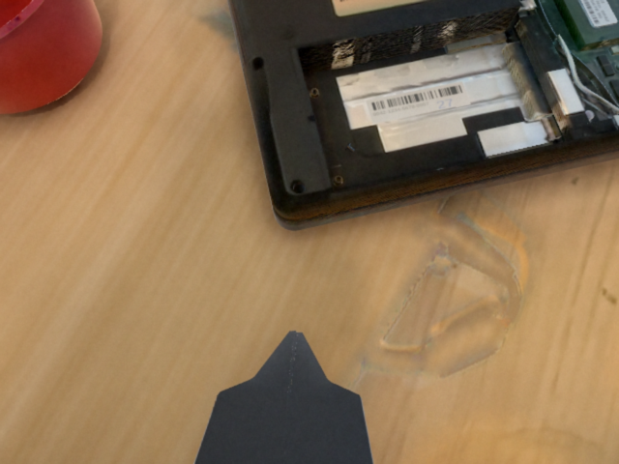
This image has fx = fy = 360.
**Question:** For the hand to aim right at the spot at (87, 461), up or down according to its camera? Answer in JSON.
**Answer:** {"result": "down"}

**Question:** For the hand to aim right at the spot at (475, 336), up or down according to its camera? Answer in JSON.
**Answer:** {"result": "down"}

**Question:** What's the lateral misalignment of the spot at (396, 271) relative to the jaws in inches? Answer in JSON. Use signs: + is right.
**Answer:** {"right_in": 1.7}

